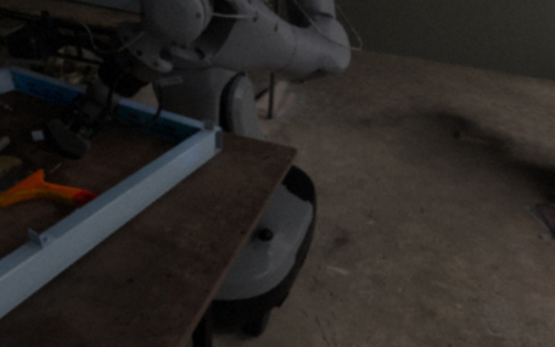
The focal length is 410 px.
Q: What's the range from the camera to the spot at x=206, y=1?
A: It's 490 mm away.
Q: what depth is the spot at x=226, y=309 at
A: Roughly 1241 mm from the viewpoint.
Q: Depth of the spot at x=163, y=167 from the viewer?
A: That's 671 mm.
Q: What is the direct line distance between the spot at x=306, y=4 and the spot at x=226, y=309?
A: Straight line: 899 mm.
Q: Depth to the spot at x=189, y=80, please.
A: 953 mm or so.
Q: I'd like the distance from the camera to the spot at x=135, y=117.
A: The depth is 862 mm.
